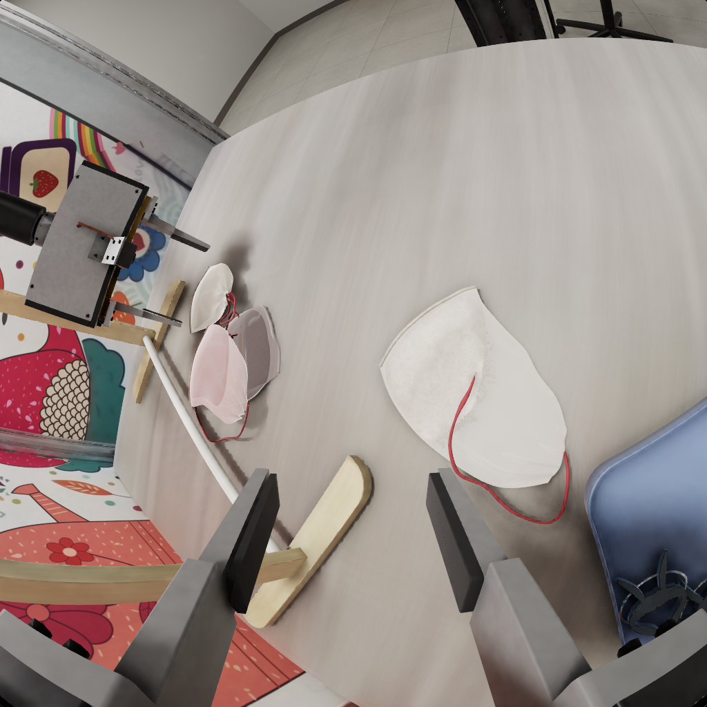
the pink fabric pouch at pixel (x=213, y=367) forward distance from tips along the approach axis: 24.7cm.
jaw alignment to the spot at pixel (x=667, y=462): Right: 18.6cm / down: 2.9cm.
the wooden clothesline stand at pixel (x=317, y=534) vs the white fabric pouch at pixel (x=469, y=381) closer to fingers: The white fabric pouch.
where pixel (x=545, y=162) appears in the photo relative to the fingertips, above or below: Above.
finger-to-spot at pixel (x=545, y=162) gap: 28.1cm.
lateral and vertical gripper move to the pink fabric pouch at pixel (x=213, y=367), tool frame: Left: 14.9cm / down: 1.9cm.
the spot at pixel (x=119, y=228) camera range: 26.8cm.
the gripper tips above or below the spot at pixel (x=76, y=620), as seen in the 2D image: Above.
